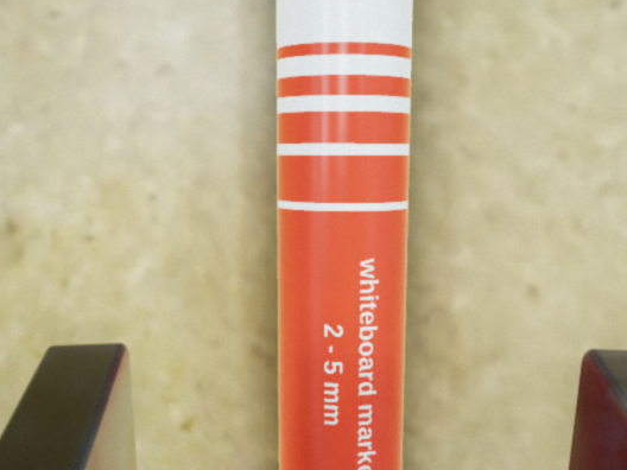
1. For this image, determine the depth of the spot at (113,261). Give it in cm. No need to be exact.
13
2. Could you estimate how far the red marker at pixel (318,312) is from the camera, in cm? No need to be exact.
11
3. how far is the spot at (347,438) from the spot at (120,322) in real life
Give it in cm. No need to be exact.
4
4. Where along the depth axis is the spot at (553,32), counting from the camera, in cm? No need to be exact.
13
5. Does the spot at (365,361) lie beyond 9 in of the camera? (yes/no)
No.
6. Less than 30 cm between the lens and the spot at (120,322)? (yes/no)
Yes.
